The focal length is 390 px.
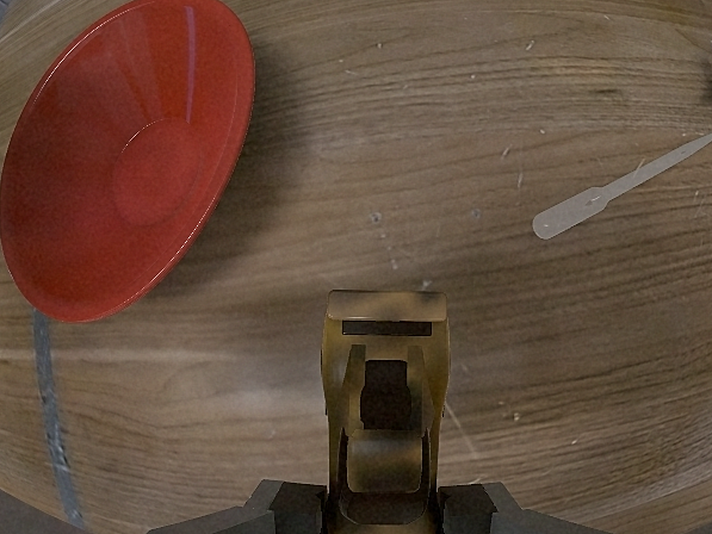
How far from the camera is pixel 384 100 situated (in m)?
0.18

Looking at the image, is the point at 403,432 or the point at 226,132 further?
the point at 226,132

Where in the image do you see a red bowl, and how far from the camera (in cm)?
(136, 165), 19.4 cm

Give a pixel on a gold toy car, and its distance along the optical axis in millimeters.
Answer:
[398,341], 71 millimeters

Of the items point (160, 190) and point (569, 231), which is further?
point (160, 190)

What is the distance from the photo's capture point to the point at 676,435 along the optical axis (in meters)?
0.14

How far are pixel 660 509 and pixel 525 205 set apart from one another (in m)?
0.18

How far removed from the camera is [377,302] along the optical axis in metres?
0.07

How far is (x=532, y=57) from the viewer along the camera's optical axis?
0.570 feet

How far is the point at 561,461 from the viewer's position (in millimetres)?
150

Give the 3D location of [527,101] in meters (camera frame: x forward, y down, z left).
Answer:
(0.172, -0.084, -0.086)

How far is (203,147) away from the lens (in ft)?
0.60

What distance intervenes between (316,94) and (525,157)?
0.11 m

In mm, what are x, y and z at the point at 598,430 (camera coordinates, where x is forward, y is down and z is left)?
(149, 78, -114)

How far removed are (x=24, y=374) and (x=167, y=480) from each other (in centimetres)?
14.1

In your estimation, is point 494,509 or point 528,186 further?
point 528,186

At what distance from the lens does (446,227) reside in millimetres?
171

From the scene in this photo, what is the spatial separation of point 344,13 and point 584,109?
0.14 m

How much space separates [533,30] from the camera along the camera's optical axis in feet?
0.58
